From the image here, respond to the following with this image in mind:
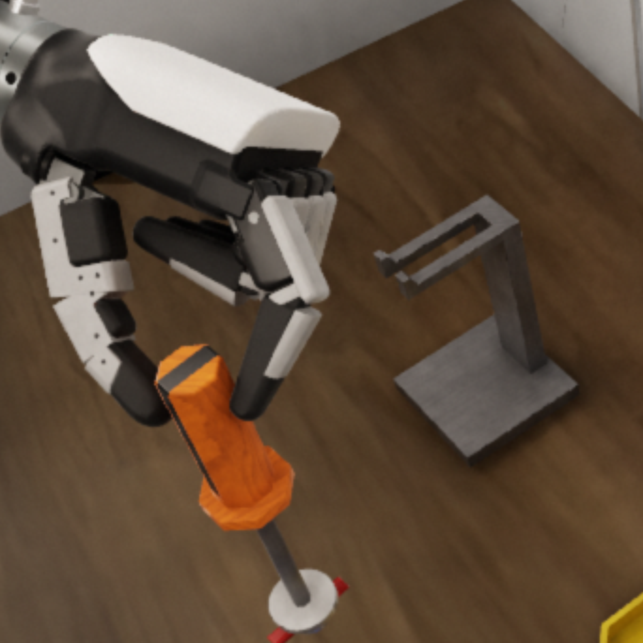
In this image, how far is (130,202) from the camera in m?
1.040

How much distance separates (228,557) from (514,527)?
0.540ft

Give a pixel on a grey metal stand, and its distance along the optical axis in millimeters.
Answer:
(459,403), 818 millimeters

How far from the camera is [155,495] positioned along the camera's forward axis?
0.842 m

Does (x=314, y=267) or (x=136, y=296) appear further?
(x=136, y=296)

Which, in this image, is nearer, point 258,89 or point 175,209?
point 258,89

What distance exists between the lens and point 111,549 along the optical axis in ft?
2.696

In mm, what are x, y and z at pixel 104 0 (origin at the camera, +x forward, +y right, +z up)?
(991, -153, 227)

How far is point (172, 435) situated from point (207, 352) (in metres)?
0.377

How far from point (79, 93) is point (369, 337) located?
404 mm

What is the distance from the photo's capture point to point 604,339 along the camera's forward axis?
0.838 metres

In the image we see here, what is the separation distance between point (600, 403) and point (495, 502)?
9.0 cm

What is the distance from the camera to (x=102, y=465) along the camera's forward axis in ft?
2.850

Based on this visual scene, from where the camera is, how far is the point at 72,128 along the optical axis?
1.686 feet

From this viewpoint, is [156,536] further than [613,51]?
No

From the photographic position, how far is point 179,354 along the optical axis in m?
0.506

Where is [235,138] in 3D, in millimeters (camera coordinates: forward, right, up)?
(484, -30, 64)

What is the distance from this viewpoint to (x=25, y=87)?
20.92 inches
